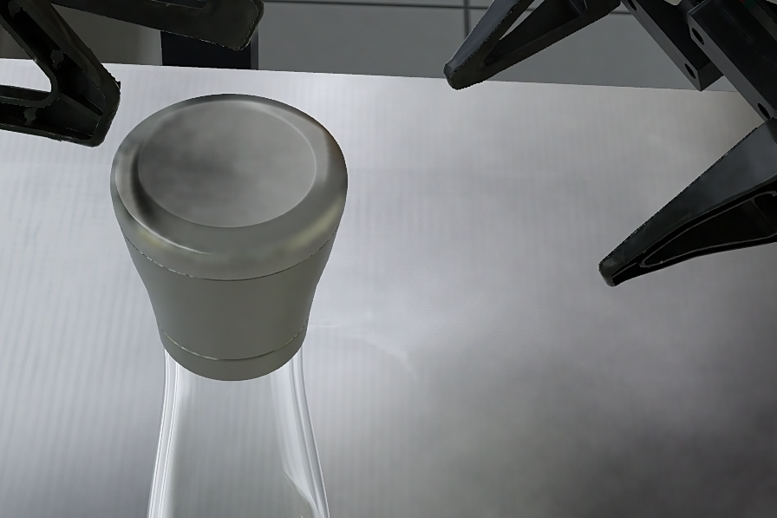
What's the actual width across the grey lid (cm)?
6.3

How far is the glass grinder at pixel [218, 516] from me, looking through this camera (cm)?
57.8

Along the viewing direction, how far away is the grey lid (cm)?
50.4

